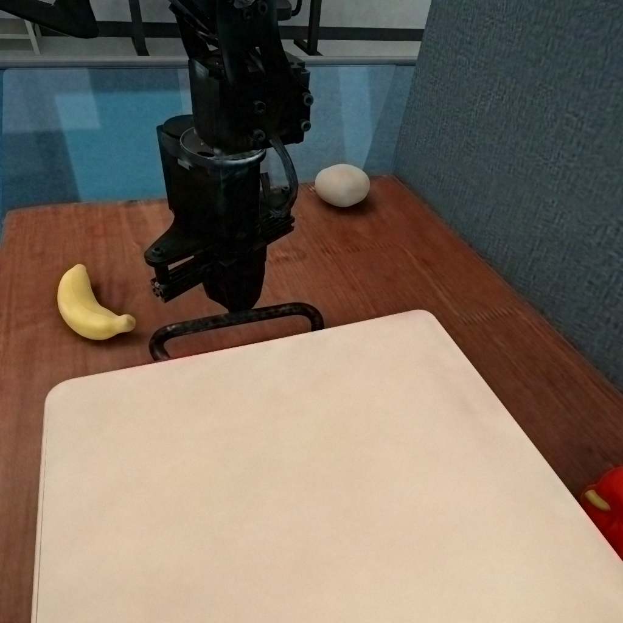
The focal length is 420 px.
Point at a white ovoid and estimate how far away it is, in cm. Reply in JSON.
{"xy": [355, 182], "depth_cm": 41.1}
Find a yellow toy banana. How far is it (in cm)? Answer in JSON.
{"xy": [70, 298], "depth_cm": 27.9}
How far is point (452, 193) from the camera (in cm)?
41.9
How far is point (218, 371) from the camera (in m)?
0.153
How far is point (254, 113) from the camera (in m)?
0.176
